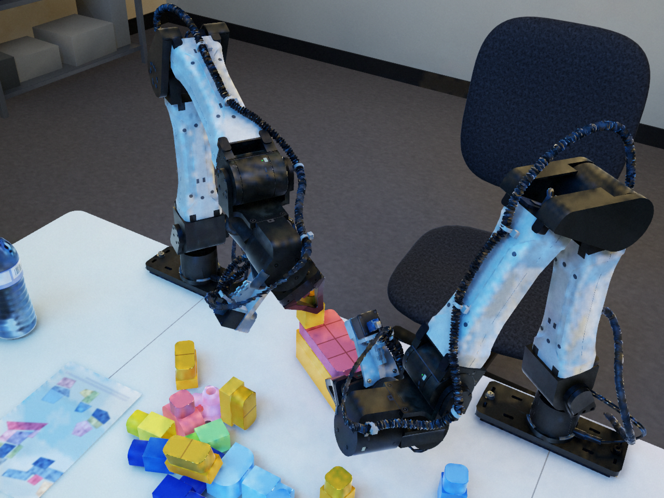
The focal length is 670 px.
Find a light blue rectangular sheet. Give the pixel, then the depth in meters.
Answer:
(84, 411), 0.927 meters

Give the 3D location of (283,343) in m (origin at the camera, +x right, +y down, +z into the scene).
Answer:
(-0.077, 0.150, 1.060)

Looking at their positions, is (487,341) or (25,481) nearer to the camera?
(487,341)

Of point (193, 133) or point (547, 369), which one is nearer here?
point (547, 369)

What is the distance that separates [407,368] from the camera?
30.07 inches

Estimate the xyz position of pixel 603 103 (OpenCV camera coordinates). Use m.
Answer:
(0.644, -0.345, 1.587)

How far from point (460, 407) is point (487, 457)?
233mm

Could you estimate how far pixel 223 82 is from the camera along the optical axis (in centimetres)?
81.6

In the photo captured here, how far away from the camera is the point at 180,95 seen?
933 millimetres

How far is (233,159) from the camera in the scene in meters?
0.774

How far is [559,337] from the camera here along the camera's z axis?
788 millimetres

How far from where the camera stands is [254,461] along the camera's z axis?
2.876 ft

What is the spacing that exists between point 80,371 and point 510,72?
48.08 inches

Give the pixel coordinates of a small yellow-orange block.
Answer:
[185,374]

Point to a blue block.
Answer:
[458,474]

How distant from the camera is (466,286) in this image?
27.34 inches

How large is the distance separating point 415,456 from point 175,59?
0.608m

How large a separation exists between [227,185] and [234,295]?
0.584 ft

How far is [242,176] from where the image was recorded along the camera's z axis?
2.512ft

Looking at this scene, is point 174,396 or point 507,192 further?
point 174,396
